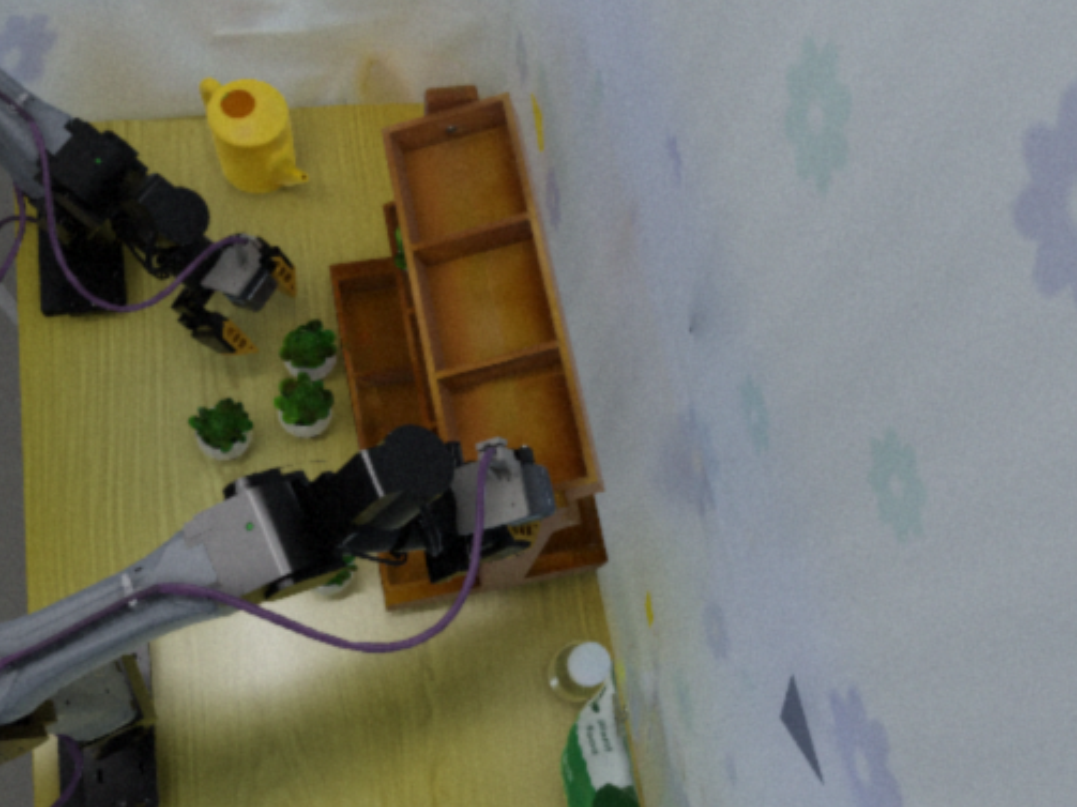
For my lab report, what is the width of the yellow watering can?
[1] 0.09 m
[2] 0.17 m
[1] 0.09 m
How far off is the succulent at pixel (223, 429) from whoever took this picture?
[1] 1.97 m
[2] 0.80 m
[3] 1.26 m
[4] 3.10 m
[3] 1.26 m
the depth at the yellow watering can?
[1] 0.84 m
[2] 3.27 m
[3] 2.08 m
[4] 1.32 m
[4] 1.32 m
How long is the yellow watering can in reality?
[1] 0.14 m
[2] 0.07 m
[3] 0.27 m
[1] 0.14 m
